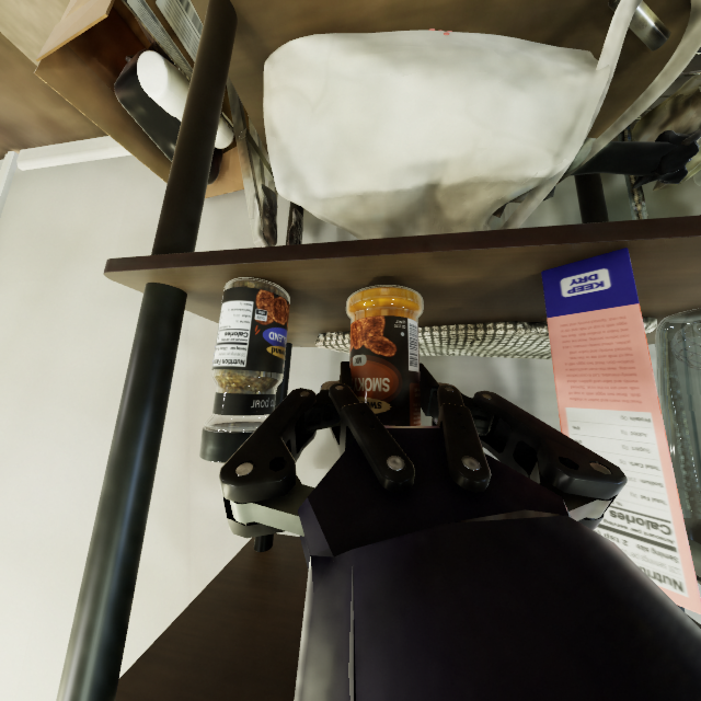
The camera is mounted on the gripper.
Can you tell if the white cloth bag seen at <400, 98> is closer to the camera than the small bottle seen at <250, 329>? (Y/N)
N
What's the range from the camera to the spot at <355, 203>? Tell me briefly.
317 mm.
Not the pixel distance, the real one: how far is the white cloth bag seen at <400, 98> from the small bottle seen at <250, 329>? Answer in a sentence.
The distance is about 307 mm.
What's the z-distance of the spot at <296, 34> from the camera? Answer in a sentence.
The camera is 276 mm from the spot at <296, 34>.
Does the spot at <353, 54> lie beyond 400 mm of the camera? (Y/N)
N
